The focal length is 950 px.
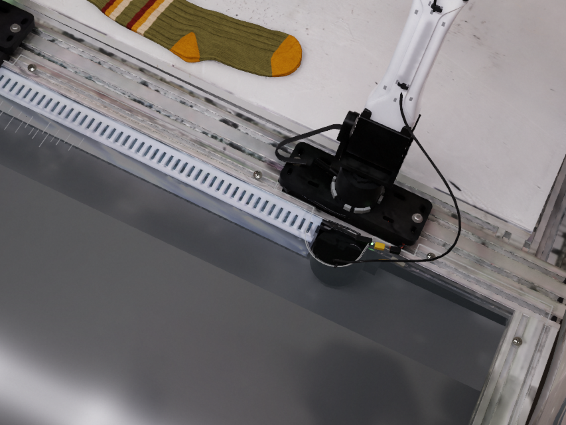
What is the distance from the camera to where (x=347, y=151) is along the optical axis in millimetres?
1204

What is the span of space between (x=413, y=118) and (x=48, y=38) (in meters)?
0.561

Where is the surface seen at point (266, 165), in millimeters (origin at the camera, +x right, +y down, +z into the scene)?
(-23, -64, 1296)

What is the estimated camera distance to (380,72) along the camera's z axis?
4.579 ft

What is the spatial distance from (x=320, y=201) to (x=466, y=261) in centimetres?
20.9

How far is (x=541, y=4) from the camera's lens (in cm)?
149.8

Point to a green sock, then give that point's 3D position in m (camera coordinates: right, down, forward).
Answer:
[194, 60], at (-0.127, -0.217, 1.359)

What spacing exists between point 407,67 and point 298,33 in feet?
1.179

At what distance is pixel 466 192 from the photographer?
4.312 feet

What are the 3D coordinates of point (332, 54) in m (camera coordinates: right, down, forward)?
(0.072, -0.233, 1.401)

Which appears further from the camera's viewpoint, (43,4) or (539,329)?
(43,4)

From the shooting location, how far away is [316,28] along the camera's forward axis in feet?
4.663

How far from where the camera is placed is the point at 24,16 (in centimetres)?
133.1

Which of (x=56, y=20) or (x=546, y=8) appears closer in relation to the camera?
(x=56, y=20)

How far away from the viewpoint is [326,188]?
4.127 feet

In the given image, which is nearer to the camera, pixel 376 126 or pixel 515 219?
pixel 376 126

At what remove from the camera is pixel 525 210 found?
51.66 inches

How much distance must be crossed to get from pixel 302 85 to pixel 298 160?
15.6 cm
